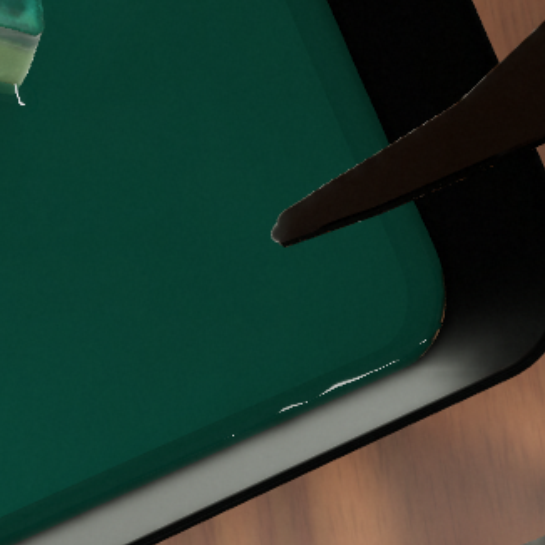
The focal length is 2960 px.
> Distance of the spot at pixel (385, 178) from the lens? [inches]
15.3 inches.
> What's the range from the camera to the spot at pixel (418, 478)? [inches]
21.8 inches.
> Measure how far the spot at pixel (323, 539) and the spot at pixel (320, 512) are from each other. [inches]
0.2 inches.
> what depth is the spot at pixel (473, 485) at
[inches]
22.1 inches.
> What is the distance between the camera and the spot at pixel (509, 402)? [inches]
22.4 inches.
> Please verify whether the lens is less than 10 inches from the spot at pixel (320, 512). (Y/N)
N.
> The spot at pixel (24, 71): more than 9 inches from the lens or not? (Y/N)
Y.
